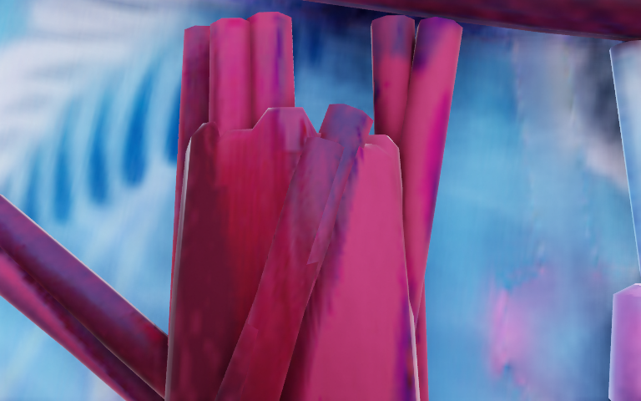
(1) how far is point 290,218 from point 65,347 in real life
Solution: Roughly 45 millimeters.
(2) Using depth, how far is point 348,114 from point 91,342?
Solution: Roughly 54 millimeters.
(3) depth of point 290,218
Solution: Roughly 99 millimeters.
